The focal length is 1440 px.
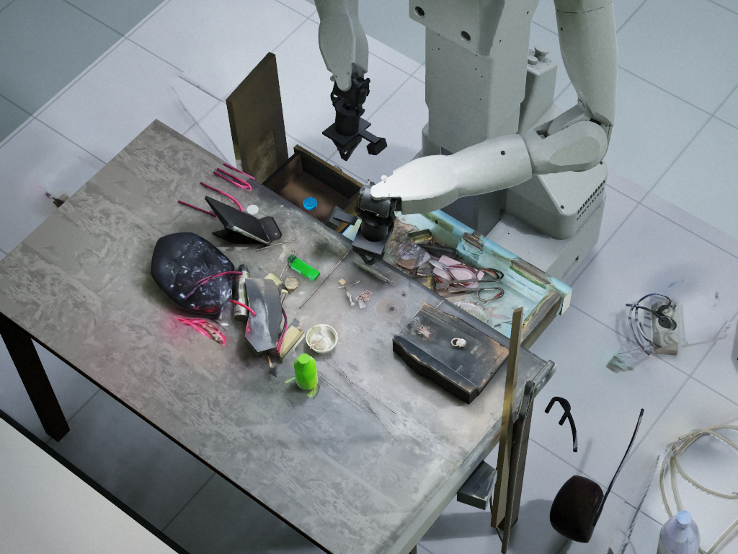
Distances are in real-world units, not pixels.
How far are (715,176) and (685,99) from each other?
300 mm

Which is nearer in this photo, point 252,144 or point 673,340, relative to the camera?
point 252,144

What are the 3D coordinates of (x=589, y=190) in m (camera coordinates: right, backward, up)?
(0.571, -3.723, 0.223)

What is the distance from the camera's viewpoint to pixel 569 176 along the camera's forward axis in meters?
3.706

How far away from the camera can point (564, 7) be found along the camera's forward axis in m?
2.822

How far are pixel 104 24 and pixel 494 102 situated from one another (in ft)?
5.879

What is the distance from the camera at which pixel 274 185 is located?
339.8 centimetres

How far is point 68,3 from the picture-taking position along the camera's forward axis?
4.642m

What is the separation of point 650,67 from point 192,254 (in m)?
1.862

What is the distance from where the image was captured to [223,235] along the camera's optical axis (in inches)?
127.69

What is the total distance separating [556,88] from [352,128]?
1.246 metres

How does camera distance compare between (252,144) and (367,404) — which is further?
(252,144)

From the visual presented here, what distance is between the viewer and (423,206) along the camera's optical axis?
9.668 feet

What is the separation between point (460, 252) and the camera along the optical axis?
3.308m

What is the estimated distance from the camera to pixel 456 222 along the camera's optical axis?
129.92 inches

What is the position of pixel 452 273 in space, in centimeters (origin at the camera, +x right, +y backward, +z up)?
(19.1, -327.9, 0.7)

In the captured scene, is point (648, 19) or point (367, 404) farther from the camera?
point (648, 19)
